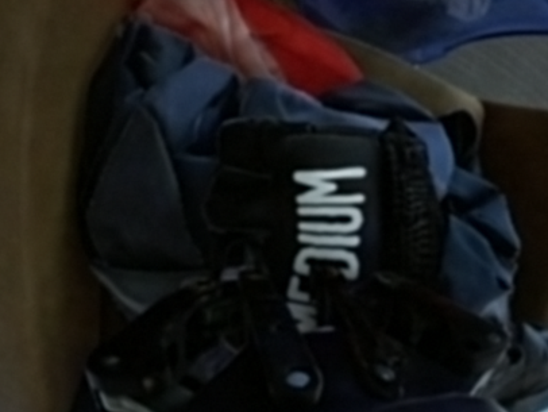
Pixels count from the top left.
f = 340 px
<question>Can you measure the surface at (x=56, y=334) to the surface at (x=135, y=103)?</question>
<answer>My estimate is 26.1 cm.</answer>
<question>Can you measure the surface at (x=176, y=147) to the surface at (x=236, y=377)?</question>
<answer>My estimate is 17.5 cm.</answer>
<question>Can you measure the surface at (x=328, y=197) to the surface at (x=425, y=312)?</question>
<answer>My estimate is 6.1 cm.</answer>
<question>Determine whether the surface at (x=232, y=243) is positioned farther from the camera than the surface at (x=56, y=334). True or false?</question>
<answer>false</answer>
